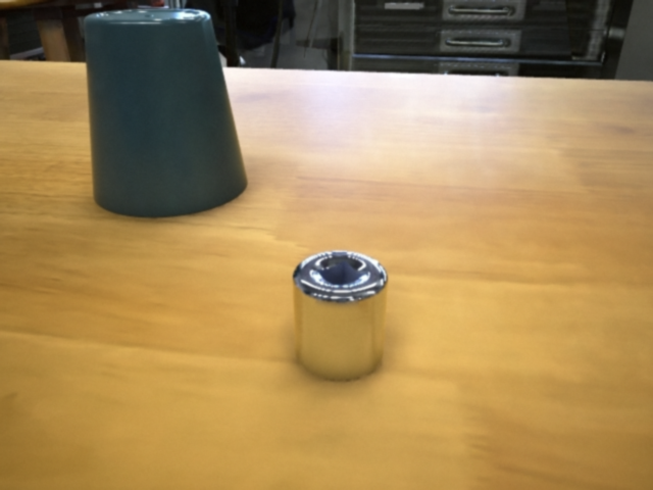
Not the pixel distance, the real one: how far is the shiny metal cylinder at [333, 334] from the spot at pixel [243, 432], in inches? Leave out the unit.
1.3
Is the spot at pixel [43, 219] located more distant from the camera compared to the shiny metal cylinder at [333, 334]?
yes
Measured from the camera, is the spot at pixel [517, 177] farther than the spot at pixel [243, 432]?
yes
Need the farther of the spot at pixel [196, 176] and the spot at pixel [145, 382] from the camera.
spot at pixel [196, 176]
